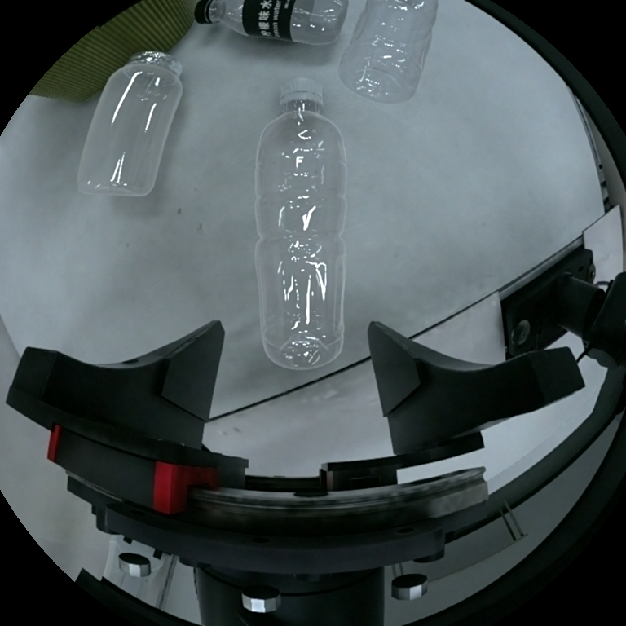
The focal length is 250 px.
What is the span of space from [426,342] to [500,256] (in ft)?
0.412

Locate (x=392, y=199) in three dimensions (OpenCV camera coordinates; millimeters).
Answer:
(68, -97, 188)

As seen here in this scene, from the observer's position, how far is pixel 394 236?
0.656ft

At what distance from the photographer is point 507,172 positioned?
172 mm

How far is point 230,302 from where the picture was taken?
0.218 meters

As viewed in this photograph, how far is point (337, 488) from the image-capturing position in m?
0.063

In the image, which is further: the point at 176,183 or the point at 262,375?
the point at 262,375

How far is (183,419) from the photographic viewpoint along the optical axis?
95mm

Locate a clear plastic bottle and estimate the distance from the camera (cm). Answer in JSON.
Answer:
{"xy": [305, 163], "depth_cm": 12.3}

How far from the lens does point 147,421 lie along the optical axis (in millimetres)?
67

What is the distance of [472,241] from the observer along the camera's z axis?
0.200 m

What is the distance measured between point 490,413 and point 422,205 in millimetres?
194

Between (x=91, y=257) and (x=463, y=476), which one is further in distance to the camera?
(x=91, y=257)

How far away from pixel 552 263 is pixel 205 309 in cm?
41.3

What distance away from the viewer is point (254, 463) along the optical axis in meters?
0.295

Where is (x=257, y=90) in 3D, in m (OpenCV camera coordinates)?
(-0.049, -0.194, 0.150)

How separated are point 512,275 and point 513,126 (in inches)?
6.83

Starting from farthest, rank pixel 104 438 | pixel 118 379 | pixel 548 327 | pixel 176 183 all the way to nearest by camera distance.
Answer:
pixel 548 327 → pixel 176 183 → pixel 118 379 → pixel 104 438
